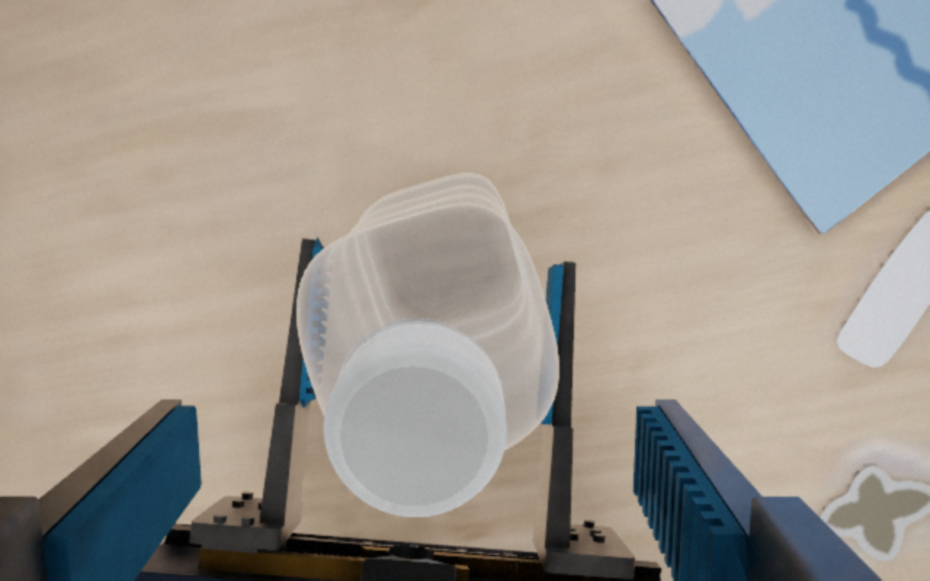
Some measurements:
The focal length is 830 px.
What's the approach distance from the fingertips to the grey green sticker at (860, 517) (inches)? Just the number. 8.5
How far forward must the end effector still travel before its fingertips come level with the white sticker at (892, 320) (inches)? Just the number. 8.5
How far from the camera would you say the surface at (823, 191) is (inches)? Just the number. 13.9
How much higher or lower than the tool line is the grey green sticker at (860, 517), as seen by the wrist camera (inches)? down 4.9
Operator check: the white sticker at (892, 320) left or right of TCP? right
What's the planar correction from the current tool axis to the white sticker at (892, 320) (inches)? right 7.8; down 1.2
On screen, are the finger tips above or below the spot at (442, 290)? below
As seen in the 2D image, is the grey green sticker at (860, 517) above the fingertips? no
